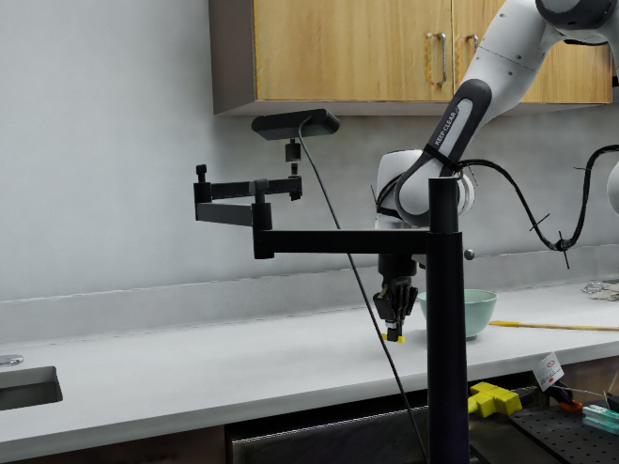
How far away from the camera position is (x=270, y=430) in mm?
1193

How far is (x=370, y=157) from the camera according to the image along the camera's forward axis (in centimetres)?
191.8

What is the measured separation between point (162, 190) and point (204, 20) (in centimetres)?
40.8

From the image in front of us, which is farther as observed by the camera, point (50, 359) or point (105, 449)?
point (50, 359)

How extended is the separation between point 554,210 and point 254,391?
1.275 metres

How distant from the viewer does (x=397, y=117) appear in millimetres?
1940

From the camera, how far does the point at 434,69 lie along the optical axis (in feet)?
5.148

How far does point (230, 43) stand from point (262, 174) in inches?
13.70

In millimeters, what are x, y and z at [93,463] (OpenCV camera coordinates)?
(-316, 340, 1111)

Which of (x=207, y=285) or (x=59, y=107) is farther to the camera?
(x=207, y=285)

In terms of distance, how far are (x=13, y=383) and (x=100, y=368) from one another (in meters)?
0.168

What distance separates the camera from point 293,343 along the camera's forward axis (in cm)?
154.4

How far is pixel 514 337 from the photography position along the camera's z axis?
4.935 ft

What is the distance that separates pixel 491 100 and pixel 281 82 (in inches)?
17.45

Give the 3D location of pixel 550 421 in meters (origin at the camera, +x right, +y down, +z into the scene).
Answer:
(0.386, 0.303, 1.169)

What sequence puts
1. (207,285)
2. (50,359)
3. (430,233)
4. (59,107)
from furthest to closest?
(207,285) > (59,107) > (50,359) > (430,233)

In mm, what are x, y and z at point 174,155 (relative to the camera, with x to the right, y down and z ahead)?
(-311, -177, 1735)

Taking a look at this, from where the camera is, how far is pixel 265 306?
1.821m

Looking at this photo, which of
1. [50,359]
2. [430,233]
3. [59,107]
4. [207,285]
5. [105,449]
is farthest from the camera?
[207,285]

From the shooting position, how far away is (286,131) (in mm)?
1266

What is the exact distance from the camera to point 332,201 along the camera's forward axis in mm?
1887

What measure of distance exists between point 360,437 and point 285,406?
147 millimetres
